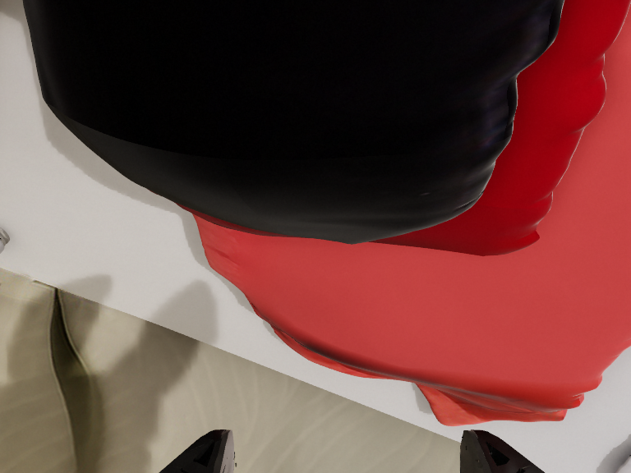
**Question:** From where this photo was taken, how far away is the point at (198, 354)?
[A] 0.401m [B] 0.092m [C] 0.192m [D] 0.044m
**Answer:** A

**Question:** From where this photo was taken, how far away is the point at (229, 249)?
[A] 0.573m [B] 0.862m [C] 0.252m [D] 0.380m
**Answer:** C

**Question:** From where this photo was taken, how far away is the point at (355, 289)?
[A] 0.238m [B] 1.034m [C] 0.496m
**Answer:** A

**Question:** From where this photo was taken, how far away is the point at (321, 143)?
[A] 0.393m [B] 0.668m [C] 0.231m [D] 0.136m
**Answer:** D

**Question:** From where this photo was taken, how far away is the point at (325, 31)?
[A] 0.121m [B] 0.237m [C] 0.466m [D] 0.062m
**Answer:** A

**Question:** From where this photo was taken, how far away is the point at (335, 418)?
[A] 0.274m [B] 0.390m
**Answer:** B

**Question:** depth from camera for the point at (465, 176)
[A] 0.281m [B] 0.532m [C] 0.149m
**Answer:** C

